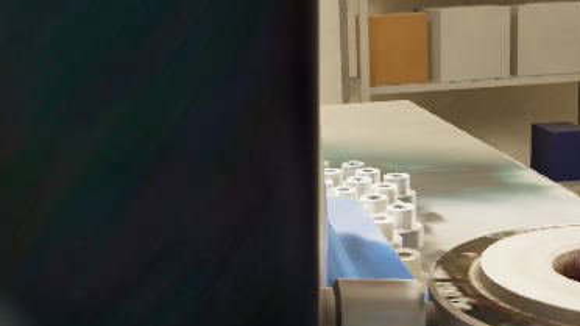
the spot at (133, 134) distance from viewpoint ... 13.4 centimeters
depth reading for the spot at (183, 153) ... 13.4 centimeters
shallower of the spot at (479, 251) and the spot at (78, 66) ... the spot at (78, 66)
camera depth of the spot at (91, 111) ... 13.3 centimeters
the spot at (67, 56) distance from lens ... 13.2 centimeters
